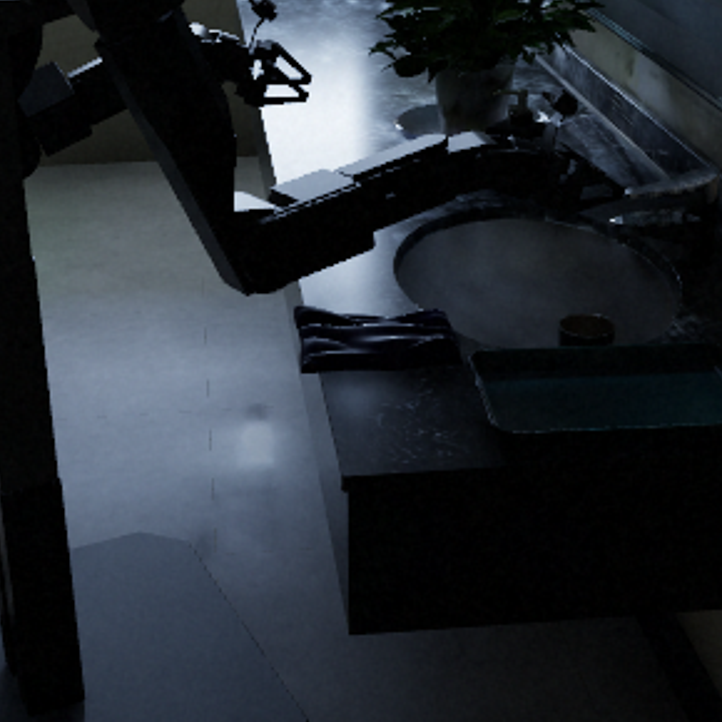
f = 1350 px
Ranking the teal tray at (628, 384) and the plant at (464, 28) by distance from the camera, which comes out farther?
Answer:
plant
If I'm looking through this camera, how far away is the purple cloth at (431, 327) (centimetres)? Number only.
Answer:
156
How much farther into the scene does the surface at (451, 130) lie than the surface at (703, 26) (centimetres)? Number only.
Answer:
45
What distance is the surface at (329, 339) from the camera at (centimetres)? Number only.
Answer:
154
